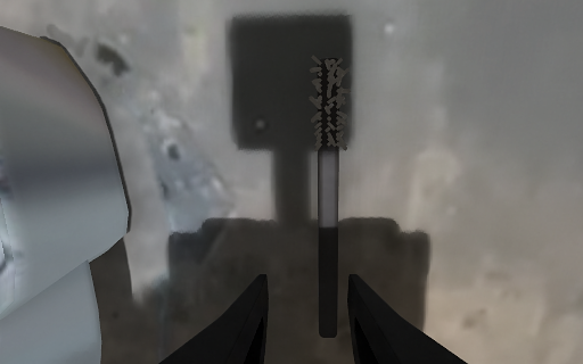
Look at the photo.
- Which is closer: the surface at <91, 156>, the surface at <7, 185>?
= surface at <7, 185>
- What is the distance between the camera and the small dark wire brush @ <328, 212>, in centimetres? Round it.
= 11
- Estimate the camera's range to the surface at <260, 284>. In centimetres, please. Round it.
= 10
